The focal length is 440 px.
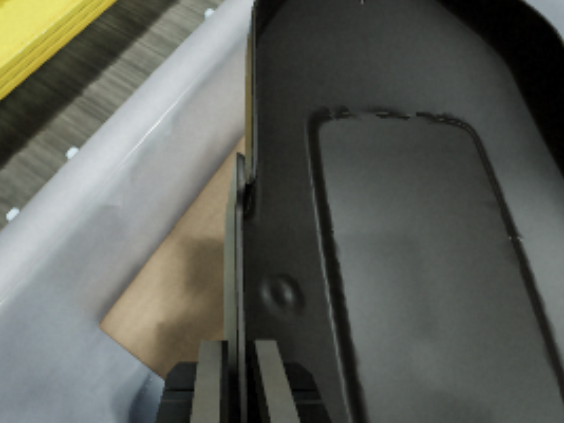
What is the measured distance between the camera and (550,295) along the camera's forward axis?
171 millimetres

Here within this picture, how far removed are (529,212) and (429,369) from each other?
7.3 centimetres

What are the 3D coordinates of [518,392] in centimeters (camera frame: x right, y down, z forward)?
(6.5, 4.7, 15.5)

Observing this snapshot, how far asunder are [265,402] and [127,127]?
0.505 ft

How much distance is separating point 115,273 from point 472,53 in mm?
217

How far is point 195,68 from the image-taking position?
22.1 centimetres

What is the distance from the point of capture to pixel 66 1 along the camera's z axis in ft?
1.849

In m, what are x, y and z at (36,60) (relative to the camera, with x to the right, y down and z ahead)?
(-0.362, -0.225, 0.566)

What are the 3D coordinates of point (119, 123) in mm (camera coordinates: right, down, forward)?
(-82, -46, 204)

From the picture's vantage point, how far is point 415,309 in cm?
15.8

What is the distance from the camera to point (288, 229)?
160 millimetres

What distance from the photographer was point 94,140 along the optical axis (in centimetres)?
19.9

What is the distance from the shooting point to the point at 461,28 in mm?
213

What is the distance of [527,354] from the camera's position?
0.160 meters

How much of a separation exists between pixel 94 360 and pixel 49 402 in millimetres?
35

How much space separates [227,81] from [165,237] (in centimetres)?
10.7

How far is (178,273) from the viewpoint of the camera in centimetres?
27.5

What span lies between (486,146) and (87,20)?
62.9cm
